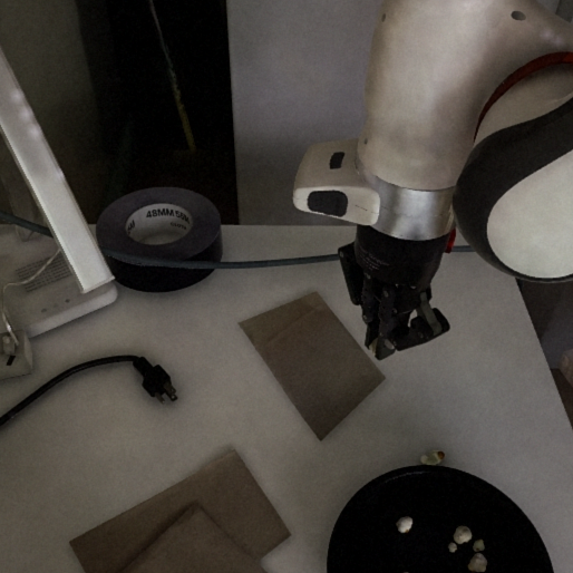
Estimate how far the blue-grey cord at pixel (x=108, y=250) lies from the white desk lamp at pixel (x=59, y=304) in the physical scene.
Answer: Approx. 106 mm.
Tell me if the blue-grey cord at pixel (x=108, y=250) is nearer to the camera than 500 mm.
Answer: No.
Estimate the true distance between the black power cord at pixel (x=161, y=381) and the brown napkin at pixel (x=223, y=487).
Answer: Approx. 130 mm.
